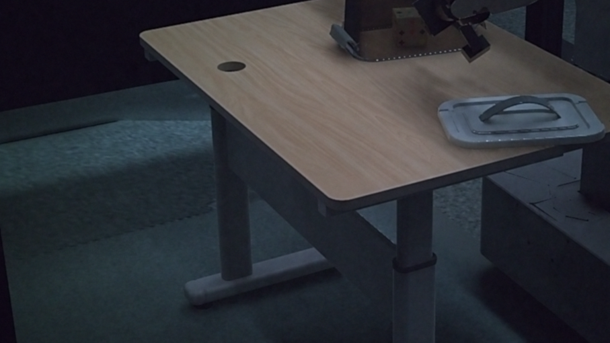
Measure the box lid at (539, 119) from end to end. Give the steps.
Actual span ~ 24.2 cm
Edges: (442, 125), (596, 116)
Apparent span = sqrt((596 - 442)**2 + (125 - 116)**2) = 154 px
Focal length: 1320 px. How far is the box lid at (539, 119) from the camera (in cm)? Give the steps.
Depth = focal length * actual span / apparent span = 1320 * 24.2 / 154 = 207.4 cm
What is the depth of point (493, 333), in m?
2.61
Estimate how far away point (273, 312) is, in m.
2.70
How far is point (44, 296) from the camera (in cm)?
277.1
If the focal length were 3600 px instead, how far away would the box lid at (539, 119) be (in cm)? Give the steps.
Depth = focal length * actual span / apparent span = 3600 * 24.2 / 154 = 565.7 cm
